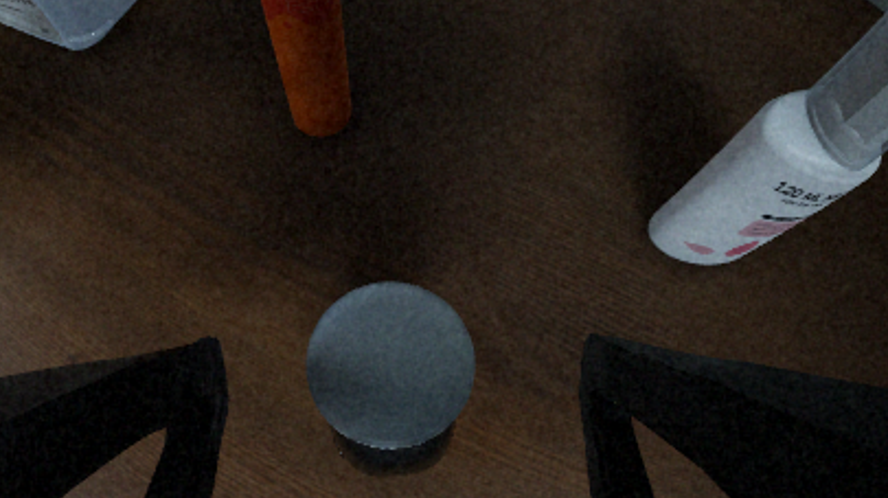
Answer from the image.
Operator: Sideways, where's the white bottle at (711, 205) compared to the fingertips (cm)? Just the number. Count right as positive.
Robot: 11.7
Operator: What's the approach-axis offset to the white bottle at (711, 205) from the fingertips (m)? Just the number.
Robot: 0.080
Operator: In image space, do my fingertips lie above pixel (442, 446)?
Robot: yes
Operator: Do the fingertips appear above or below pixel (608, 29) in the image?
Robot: below
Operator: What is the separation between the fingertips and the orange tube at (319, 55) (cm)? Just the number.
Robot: 13.1
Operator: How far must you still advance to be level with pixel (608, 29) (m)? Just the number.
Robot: 0.198
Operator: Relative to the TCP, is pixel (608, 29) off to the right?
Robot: yes
